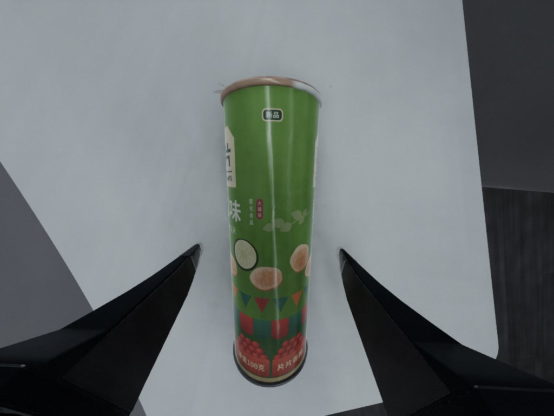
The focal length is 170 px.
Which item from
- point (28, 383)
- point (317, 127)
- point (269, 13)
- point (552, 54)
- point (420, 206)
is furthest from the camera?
point (552, 54)

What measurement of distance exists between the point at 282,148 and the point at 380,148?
114 mm

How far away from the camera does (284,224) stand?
0.332 feet

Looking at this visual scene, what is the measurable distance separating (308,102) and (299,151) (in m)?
0.028

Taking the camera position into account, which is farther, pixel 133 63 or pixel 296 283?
pixel 133 63

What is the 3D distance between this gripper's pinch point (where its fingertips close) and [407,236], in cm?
15.2

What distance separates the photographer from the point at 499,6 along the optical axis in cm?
26.1

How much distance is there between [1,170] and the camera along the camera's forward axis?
36.4 cm

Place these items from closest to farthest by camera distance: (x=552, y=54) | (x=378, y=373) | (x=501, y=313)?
(x=378, y=373)
(x=552, y=54)
(x=501, y=313)

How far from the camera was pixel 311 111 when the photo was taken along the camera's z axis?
0.319ft

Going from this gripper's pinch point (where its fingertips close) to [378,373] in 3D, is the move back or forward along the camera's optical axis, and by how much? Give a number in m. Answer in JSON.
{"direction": "back", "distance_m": 0.040}

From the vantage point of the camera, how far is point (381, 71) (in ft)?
0.468

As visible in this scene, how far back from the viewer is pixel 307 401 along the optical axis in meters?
0.217

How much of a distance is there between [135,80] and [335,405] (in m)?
0.425

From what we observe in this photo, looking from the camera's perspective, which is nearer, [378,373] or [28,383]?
[28,383]

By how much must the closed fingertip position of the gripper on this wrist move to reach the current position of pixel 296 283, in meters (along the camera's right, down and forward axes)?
(0.019, 0.022, 0.004)

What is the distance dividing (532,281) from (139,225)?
5.689ft

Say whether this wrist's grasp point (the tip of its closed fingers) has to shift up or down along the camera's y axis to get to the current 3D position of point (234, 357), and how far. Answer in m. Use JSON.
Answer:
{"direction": "down", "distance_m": 0.096}

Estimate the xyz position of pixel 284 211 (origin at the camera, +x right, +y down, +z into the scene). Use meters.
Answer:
(0.004, 0.002, 0.100)

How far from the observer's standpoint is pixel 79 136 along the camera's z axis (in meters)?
0.155

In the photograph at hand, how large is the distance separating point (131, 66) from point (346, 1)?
0.608 ft

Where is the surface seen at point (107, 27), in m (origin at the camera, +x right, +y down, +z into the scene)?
(-0.139, -0.148, 0.138)

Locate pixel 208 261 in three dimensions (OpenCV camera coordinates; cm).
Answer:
(-7.3, 5.7, 17.9)

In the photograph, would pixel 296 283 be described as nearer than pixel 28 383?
No

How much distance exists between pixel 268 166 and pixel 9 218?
623mm

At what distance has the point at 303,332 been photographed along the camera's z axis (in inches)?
5.16

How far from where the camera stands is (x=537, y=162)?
0.273 metres
